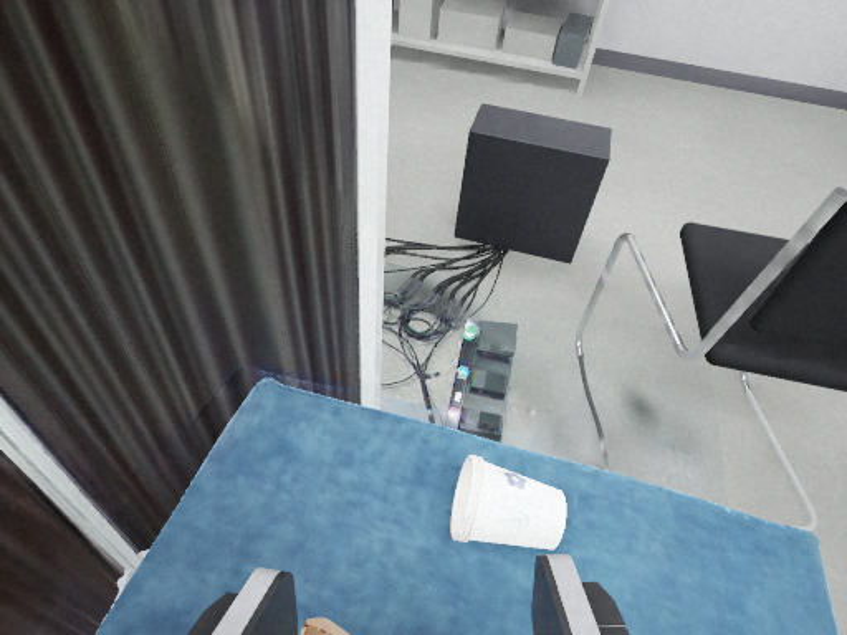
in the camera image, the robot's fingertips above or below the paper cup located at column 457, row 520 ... Below
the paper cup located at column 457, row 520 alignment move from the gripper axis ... Right 3.4 cm / down 23.9 cm
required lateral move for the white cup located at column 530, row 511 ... Right
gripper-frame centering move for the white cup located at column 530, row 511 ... Right 9.3 cm / down 20.2 cm
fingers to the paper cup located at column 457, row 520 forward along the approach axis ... 31.9 cm
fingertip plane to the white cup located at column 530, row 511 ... 28.4 cm
